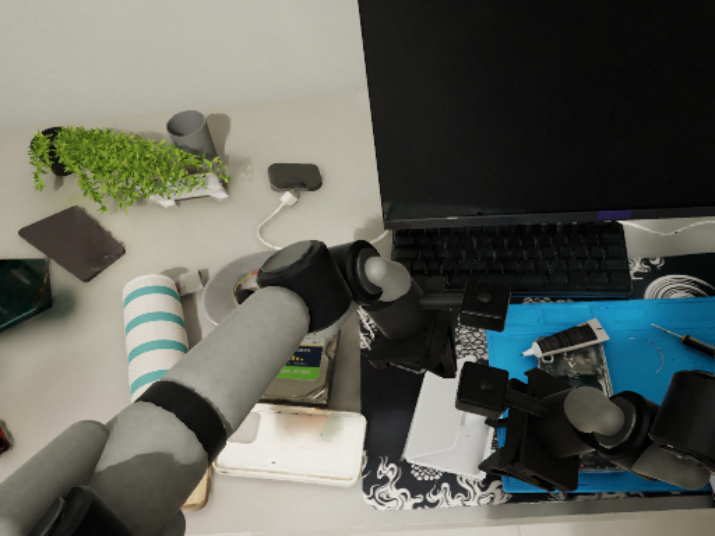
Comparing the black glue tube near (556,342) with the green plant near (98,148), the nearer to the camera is the black glue tube.
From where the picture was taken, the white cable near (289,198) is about 95.7 centimeters away.
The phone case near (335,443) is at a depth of 72.8 centimeters.
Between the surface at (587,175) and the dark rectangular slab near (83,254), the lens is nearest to the surface at (587,175).
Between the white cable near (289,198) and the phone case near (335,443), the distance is 38.4 centimeters.
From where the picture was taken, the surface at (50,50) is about 103.2 centimeters away.
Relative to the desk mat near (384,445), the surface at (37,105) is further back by 39.3 centimeters.
